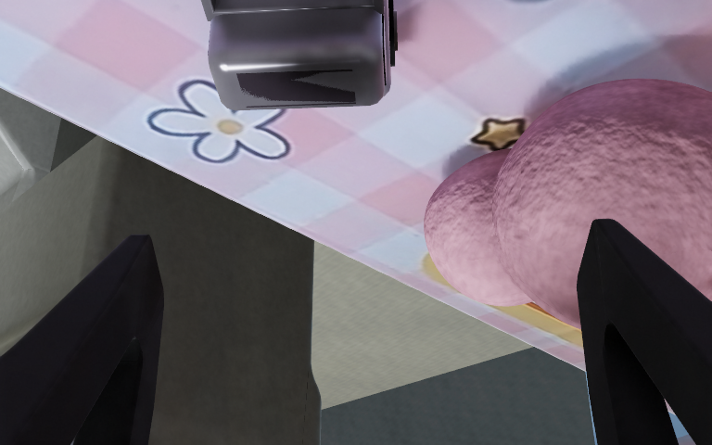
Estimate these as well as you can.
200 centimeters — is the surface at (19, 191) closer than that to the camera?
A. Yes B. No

A

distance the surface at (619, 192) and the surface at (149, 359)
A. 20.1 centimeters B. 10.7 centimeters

B

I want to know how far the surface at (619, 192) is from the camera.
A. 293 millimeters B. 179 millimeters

B

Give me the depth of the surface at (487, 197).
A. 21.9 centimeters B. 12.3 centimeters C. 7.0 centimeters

A

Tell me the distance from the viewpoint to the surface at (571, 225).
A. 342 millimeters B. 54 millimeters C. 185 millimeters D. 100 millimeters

C

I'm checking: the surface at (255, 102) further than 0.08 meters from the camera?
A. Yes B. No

A

